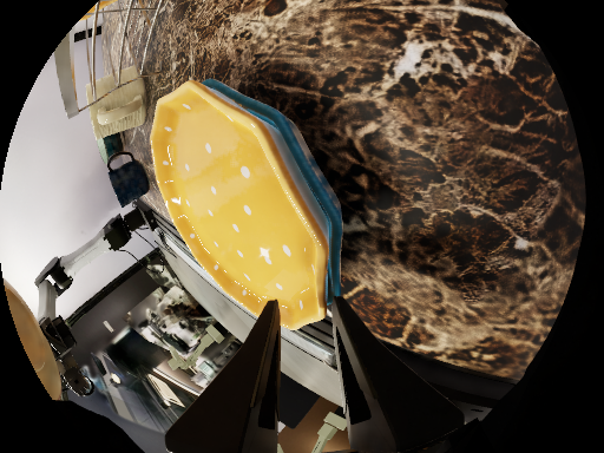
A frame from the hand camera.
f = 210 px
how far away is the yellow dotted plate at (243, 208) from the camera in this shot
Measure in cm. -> Roughly 12.5 cm from the viewpoint.
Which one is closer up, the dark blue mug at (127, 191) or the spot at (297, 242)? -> The spot at (297, 242), by the look of it.
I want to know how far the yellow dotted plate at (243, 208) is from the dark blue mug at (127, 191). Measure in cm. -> They're about 38.1 cm apart.
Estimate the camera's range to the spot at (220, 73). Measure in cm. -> The depth is 11.2 cm.
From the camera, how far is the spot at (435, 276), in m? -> Its depth is about 0.099 m.
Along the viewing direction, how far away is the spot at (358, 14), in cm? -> 5.3 cm.
